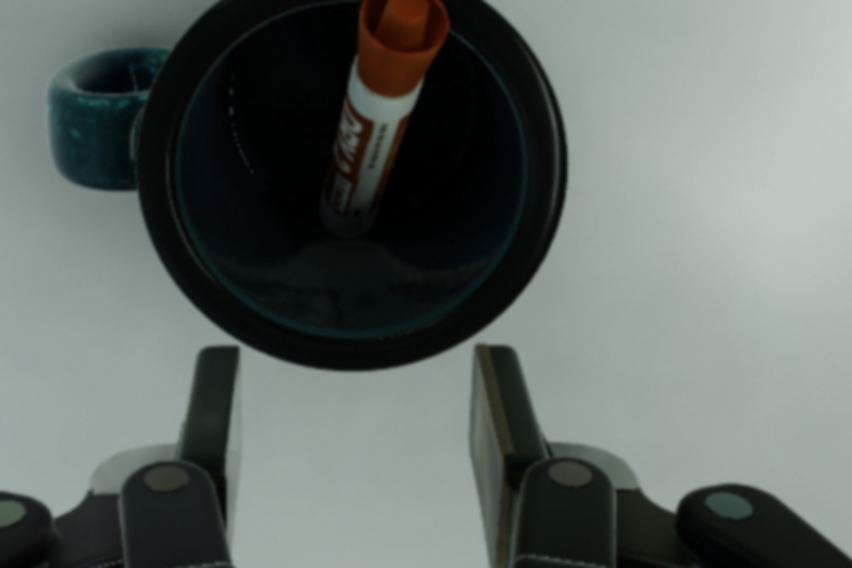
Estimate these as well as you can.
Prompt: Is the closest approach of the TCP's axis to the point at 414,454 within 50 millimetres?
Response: No

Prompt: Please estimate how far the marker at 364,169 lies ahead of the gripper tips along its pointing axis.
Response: 112 millimetres

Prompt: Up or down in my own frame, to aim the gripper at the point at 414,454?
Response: Down

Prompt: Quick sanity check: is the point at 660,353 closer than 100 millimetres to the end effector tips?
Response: No

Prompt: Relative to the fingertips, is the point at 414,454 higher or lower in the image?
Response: Lower

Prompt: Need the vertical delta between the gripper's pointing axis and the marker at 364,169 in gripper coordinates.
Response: Up 3 millimetres

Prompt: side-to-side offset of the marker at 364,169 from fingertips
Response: Right 4 millimetres

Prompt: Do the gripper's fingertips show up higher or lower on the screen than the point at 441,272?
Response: Lower

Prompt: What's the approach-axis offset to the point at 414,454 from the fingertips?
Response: 172 millimetres

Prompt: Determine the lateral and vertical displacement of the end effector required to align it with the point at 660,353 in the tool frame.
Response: Right 107 millimetres, then down 83 millimetres

